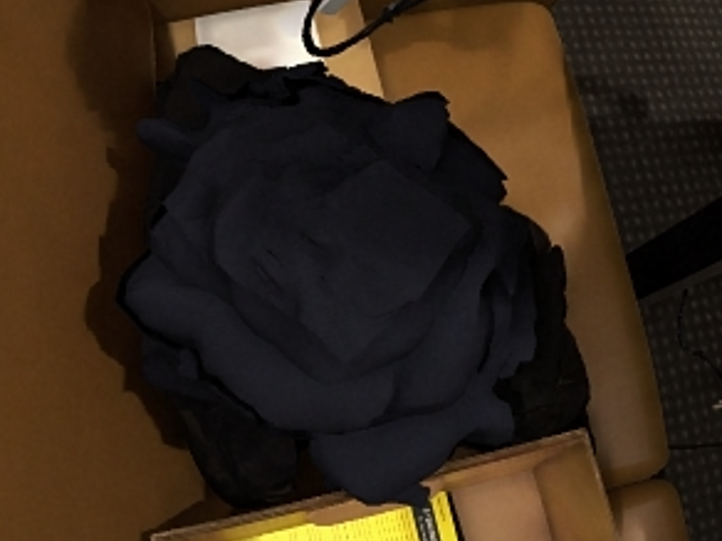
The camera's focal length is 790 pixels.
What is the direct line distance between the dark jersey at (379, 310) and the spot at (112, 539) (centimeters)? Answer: 24.6 cm
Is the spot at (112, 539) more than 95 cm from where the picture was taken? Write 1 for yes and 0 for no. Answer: 0
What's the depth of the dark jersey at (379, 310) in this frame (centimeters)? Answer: 43.2 cm
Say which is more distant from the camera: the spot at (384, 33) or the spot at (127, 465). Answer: the spot at (384, 33)
